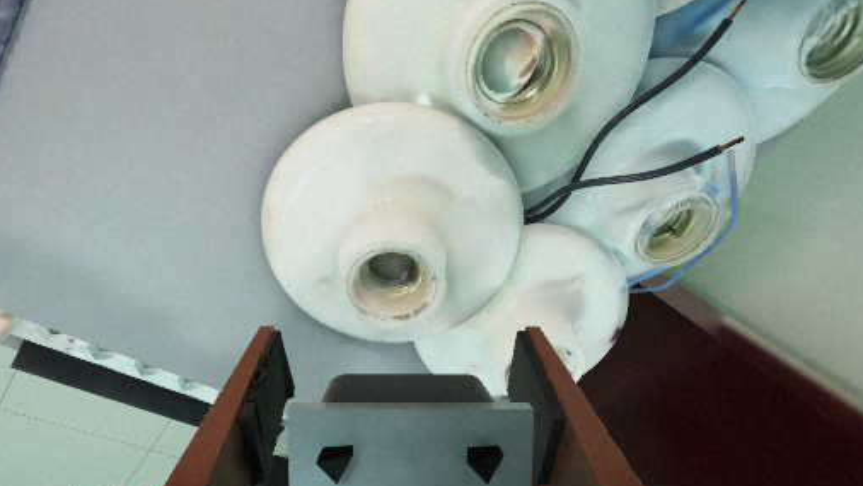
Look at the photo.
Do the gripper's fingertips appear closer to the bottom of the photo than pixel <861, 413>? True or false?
false
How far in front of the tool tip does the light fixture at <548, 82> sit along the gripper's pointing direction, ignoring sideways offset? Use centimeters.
8
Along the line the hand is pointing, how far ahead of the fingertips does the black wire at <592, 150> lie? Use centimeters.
10
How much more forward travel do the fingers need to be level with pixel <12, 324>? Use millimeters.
105
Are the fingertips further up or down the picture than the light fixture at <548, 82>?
down
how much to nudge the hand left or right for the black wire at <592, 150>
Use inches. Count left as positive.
-4
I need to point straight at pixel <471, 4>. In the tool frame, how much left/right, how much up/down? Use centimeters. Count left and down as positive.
[-3, -10]
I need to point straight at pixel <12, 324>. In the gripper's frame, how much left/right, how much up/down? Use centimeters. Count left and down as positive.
[23, 6]
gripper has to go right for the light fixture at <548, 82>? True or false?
true
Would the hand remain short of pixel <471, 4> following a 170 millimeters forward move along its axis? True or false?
false
